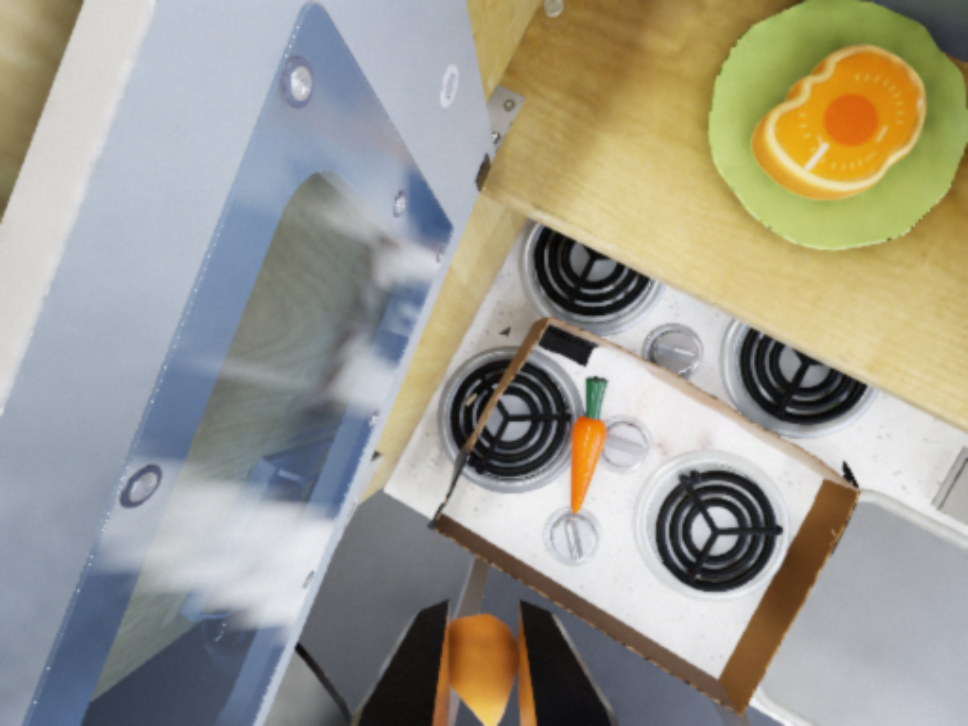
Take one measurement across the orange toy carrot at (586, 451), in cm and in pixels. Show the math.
Actual size ≈ 12.7 cm
Edges: (576, 513), (599, 376)
Size in pixels = √((599 - 576)² + (513 - 376)²) = 139 px
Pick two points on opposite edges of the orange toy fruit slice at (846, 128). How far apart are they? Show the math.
Actual size ≈ 4.8 cm
Edges: (799, 81), (888, 169)
Size in pixels = √((888 - 799)² + (169 - 81)²) = 125 px
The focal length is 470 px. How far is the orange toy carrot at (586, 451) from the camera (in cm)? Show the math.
Distance from the camera = focal length × actual size / size in pixels = 470 × 12.7 / 139 = 42.9 cm
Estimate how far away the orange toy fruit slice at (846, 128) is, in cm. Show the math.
Distance from the camera = focal length × actual size / size in pixels = 470 × 4.8 / 125 = 18.0 cm
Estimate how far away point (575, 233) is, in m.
0.208
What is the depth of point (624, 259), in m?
0.206
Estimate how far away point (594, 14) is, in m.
0.209
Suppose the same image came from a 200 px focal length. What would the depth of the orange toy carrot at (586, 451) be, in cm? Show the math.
Distance from the camera = focal length × actual size / size in pixels = 200 × 12.7 / 139 = 18.3 cm
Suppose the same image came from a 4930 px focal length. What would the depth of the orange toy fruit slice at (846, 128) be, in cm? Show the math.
Distance from the camera = focal length × actual size / size in pixels = 4930 × 4.8 / 125 = 189.3 cm
